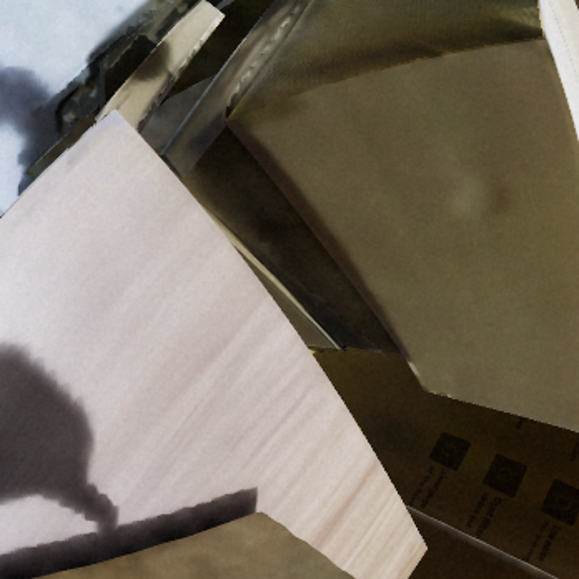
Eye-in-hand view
- Camera-to-pixel (x=167, y=15) range, in cm?
= 70.9
- Please report the distance between the lens and the tan box at (x=503, y=230). Report lengths in cm.
= 35.4
- If you measured from the camera, would pixel (x=44, y=215) or pixel (x=408, y=200) be closer?
= pixel (x=44, y=215)
